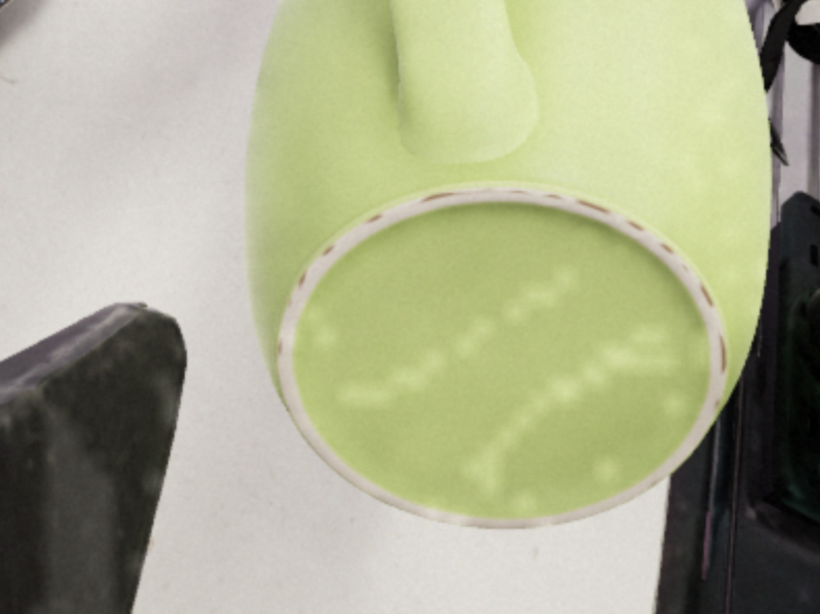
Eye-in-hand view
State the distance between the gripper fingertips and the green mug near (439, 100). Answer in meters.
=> 0.023 m
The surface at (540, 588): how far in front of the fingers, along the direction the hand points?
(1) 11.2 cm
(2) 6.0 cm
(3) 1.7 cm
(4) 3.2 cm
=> 1
